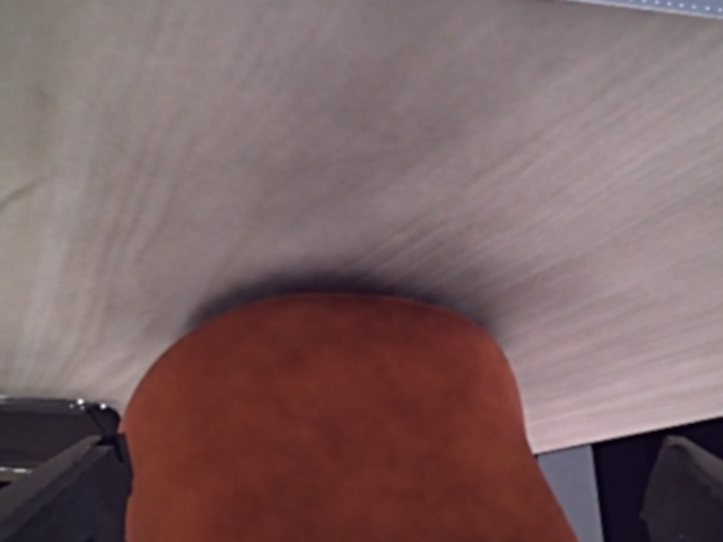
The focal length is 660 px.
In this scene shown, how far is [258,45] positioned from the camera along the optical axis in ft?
0.284

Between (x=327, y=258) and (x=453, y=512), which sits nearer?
(x=453, y=512)

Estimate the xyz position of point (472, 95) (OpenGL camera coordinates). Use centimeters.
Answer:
(1.6, 2.5, -9.4)

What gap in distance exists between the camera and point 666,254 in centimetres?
14.0

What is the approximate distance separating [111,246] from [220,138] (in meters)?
0.049

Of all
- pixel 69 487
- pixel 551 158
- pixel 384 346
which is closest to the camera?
pixel 69 487

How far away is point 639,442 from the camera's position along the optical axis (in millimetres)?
1727

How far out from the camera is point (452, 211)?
0.125 m

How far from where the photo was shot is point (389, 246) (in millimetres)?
139

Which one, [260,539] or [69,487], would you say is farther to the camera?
[260,539]

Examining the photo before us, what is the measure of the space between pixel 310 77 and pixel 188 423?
0.245 ft

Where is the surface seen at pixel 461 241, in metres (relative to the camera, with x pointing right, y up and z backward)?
(0.021, 0.006, -0.137)

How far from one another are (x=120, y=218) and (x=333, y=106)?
0.055 meters

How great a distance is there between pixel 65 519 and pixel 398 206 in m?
0.073

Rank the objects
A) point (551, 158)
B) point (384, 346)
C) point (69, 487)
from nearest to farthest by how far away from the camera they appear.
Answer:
point (69, 487), point (551, 158), point (384, 346)

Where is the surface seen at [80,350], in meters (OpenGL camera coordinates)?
(-0.086, -0.025, -0.208)

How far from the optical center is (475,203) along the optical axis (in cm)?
12.2

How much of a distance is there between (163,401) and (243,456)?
0.101 feet

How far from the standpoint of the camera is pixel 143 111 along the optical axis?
0.100 meters

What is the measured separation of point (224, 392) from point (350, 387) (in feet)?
0.084

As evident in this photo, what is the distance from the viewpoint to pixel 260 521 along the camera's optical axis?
11.2 cm

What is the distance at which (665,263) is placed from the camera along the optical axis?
0.144 meters

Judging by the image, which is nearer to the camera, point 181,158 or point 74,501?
point 74,501
